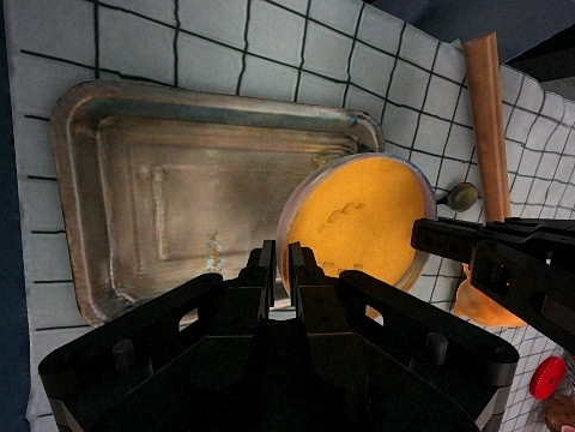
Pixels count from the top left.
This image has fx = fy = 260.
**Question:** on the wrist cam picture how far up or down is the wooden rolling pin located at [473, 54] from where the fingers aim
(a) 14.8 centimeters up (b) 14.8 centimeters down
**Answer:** a

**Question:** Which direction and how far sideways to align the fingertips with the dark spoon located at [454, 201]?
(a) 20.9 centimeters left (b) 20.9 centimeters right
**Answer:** b

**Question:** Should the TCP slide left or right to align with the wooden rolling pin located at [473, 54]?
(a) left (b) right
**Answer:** b

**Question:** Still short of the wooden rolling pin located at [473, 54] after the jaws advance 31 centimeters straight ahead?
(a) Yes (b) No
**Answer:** b

